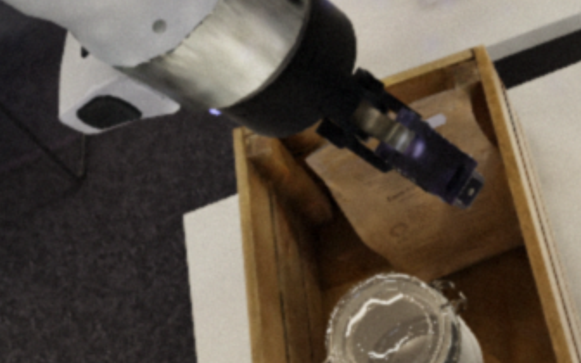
Seen from the camera, the surface at (61, 291) lies further off than the surface at (272, 30) by about 1.60 m.
The camera is separated from the surface at (31, 73) by 2.37 m.
The surface at (31, 73) and the surface at (201, 223) sit about 1.48 m from each other.
The surface at (272, 30) and the surface at (40, 61) are 2.04 m apart.
Measured in 3D, the distance from the surface at (97, 33) to the surface at (6, 204) is 1.86 m.
Between the surface at (97, 33) and the surface at (201, 223), the lens is nearest to the surface at (97, 33).
In camera coordinates, the surface at (6, 204) has a depth of 2.20 m.
